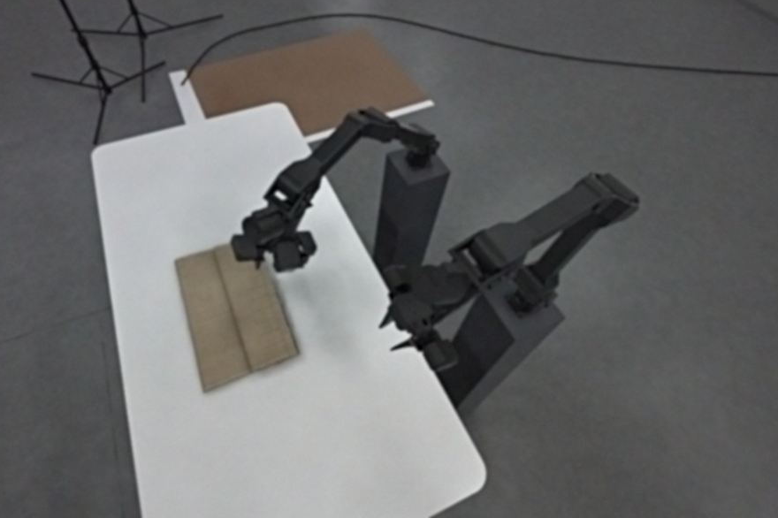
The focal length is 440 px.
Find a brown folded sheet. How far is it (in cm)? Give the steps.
Position in the image: (241, 302)
Endpoints: (189, 326), (276, 292)
Size in pixels = √((276 - 189)² + (326 - 292)²) = 93 px
Real size ≈ 20.1 cm
Depth = focal length · real size / size in pixels = 440 · 20.1 / 93 = 95.1 cm
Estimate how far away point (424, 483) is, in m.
0.800
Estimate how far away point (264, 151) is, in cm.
129.7
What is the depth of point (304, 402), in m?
0.878
